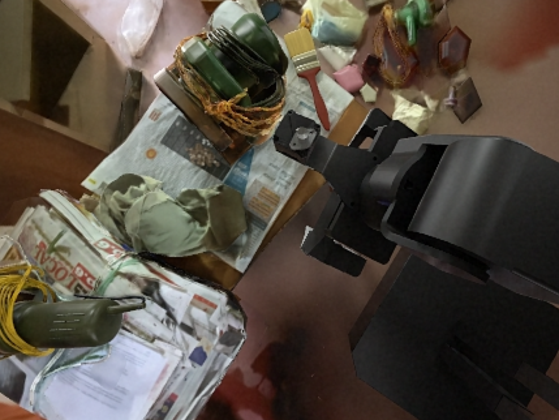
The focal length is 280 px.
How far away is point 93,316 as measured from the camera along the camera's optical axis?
0.453m

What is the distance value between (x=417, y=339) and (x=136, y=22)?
2028 mm

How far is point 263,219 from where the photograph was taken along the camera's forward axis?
596 mm

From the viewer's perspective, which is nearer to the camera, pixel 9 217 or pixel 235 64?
pixel 235 64

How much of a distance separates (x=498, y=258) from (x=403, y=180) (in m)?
0.068

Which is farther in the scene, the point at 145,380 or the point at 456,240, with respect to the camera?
the point at 145,380

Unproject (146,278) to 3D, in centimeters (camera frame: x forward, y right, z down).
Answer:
(52.1, -22.6, 12.1)

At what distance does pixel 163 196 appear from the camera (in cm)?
58.7

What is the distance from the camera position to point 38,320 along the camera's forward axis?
462 mm

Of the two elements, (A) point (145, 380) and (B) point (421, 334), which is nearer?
(A) point (145, 380)

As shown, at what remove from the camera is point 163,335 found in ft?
1.723

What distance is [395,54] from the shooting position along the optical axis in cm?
129.2

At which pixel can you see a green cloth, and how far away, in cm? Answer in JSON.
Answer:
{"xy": [162, 228], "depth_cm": 54.3}

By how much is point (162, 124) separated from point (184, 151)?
82 mm

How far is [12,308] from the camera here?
0.466m

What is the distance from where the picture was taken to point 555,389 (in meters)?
0.494

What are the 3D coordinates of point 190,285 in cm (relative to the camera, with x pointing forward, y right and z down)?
(55.1, -16.1, 14.2)

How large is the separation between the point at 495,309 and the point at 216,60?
3.820ft
